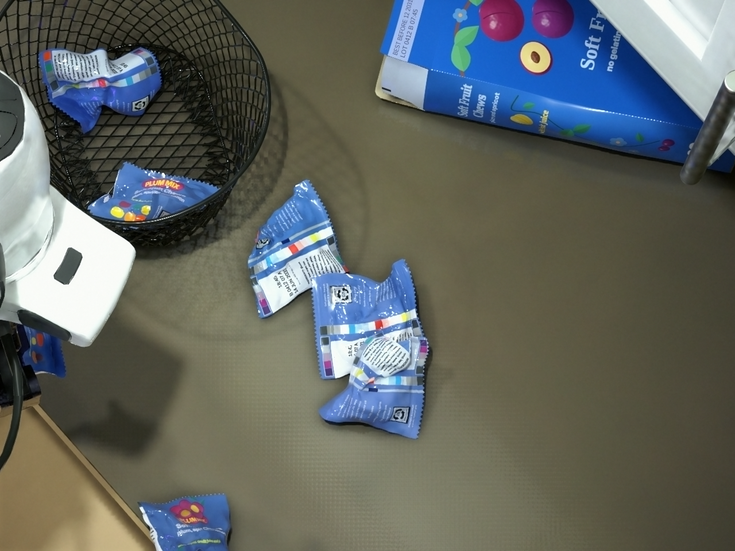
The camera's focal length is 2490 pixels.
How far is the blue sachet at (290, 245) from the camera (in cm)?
170.4
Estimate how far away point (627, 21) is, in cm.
126.2
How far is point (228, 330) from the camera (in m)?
1.688
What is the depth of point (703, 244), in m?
1.716
